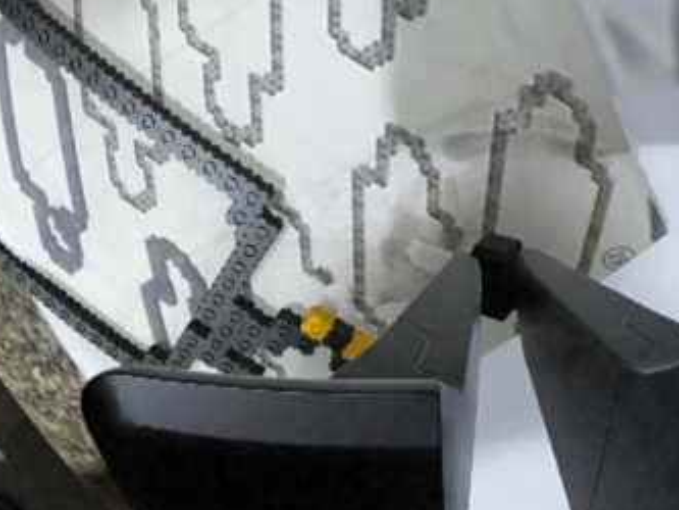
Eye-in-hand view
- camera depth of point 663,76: 12 cm
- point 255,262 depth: 16 cm
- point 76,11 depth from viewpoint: 14 cm
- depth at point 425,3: 12 cm
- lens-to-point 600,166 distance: 13 cm
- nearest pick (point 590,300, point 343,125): point 590,300
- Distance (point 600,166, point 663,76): 3 cm
